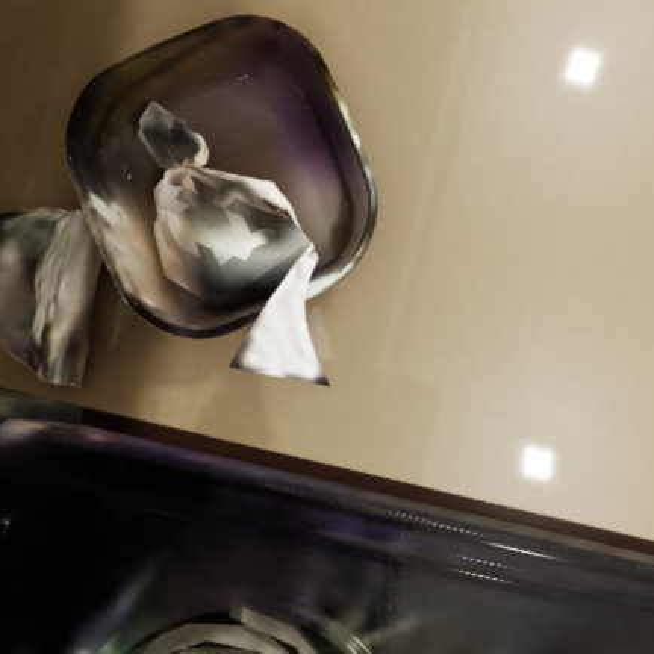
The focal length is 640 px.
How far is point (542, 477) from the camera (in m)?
0.366
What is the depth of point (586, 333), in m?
0.367
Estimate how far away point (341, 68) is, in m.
0.362
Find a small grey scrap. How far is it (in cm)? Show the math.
Pixel: (165, 138)
Opposite edges: (154, 157), (187, 124)
Apparent size = sqrt((187 - 154)^2 + (157 - 124)^2) = 47 px
Physical size: about 2.3 cm
Distance from the camera = focal length * physical size / apparent size = 640 * 2.3 / 47 = 31.3 cm
